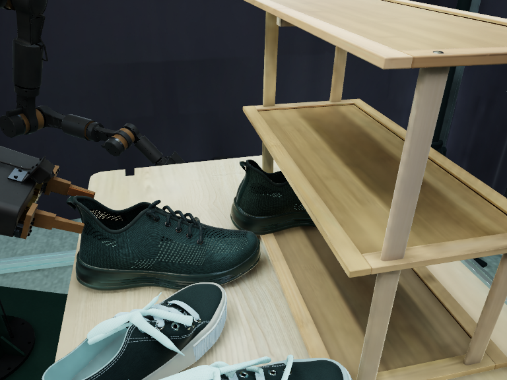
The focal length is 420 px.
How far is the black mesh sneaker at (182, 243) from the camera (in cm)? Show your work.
True size ~ 25.2 cm
Edge pixels: (80, 243), (259, 243)
Apparent size = 259 - 80 = 179 px
Depth = focal length * true size / apparent size = 420 * 25.2 / 179 = 59.1 cm
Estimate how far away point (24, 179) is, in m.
0.534
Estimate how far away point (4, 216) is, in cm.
49.3
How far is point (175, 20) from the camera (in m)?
1.839
